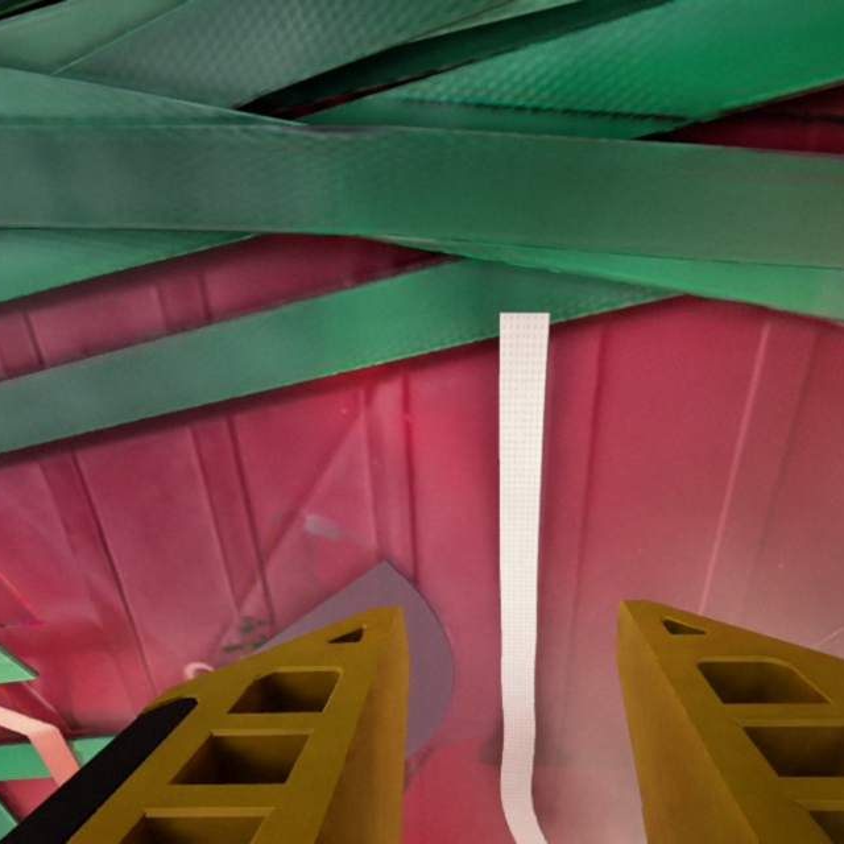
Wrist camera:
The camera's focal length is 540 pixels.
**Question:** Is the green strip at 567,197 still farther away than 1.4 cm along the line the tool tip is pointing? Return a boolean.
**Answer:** True

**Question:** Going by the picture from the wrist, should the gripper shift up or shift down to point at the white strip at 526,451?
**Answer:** Up.

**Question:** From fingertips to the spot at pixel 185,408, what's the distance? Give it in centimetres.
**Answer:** 8.0 cm.

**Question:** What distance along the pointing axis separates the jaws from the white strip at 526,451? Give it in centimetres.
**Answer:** 2.7 cm.

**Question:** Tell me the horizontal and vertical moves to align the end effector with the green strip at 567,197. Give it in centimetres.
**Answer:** Right by 0.7 cm, up by 6.4 cm.

